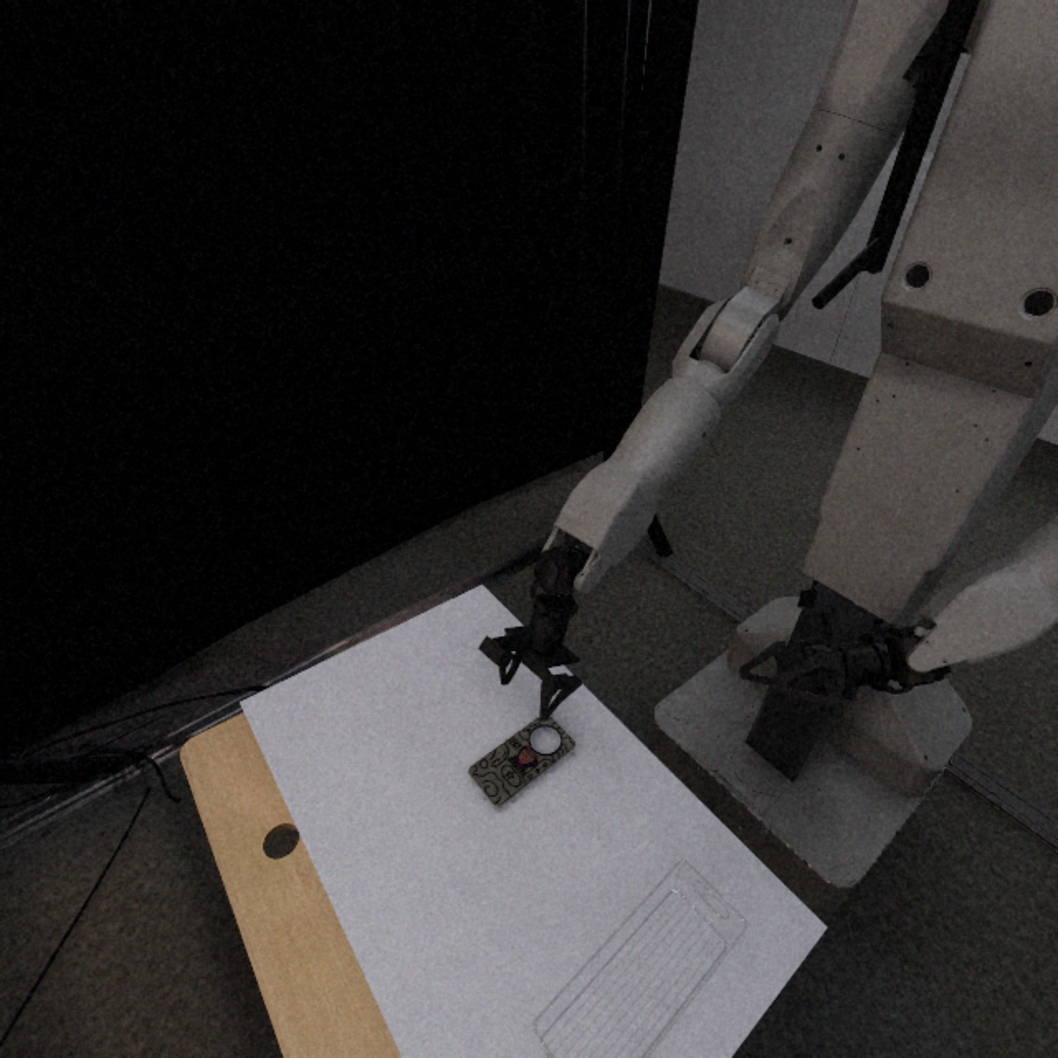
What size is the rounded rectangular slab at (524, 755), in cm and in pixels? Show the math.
True span ≈ 16.4 cm
Endpoints: (481, 791), (561, 727)
Apparent span = √((561 - 481)² + (791 - 727)²) = 102 px
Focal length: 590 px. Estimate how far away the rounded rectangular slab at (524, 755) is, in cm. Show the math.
Distance = focal length · true span / apparent span = 590 · 16.4 / 102 = 94.9 cm
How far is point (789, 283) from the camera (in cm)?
83.6
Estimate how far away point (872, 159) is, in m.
0.73
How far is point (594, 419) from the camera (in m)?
2.55
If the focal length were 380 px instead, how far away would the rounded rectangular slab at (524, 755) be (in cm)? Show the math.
Distance = focal length · true span / apparent span = 380 · 16.4 / 102 = 61.1 cm
